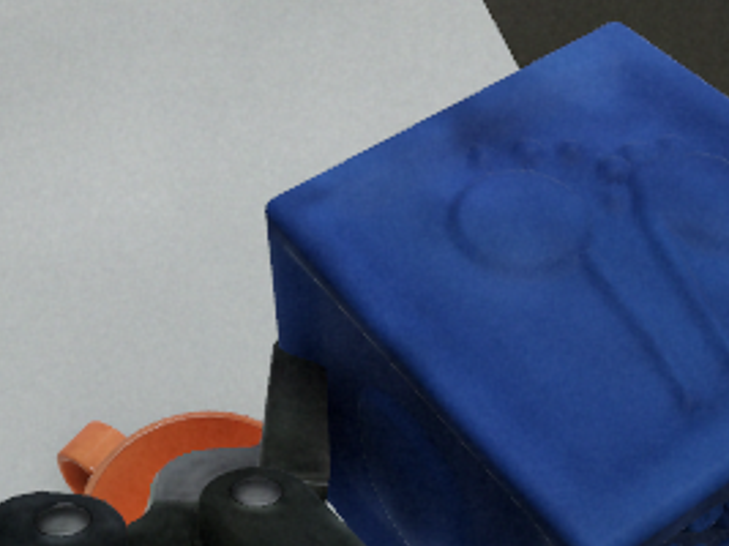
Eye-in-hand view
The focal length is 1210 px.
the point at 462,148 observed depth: 14cm
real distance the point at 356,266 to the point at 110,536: 4cm
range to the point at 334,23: 47cm
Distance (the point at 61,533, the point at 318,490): 3cm
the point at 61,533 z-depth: 11cm
